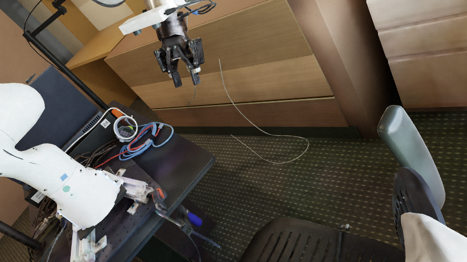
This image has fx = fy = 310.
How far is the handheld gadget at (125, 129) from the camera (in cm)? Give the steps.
Actual span ≈ 10.1 cm
Endpoints: (125, 115), (125, 141)
Span in pixels = 141 − 115 = 26 px
Distance from the camera = focal length × actual span ÷ span in pixels = 310 × 10.1 ÷ 26 = 120.4 cm
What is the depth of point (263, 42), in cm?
127.7
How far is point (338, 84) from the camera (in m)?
1.27
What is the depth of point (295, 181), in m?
1.51
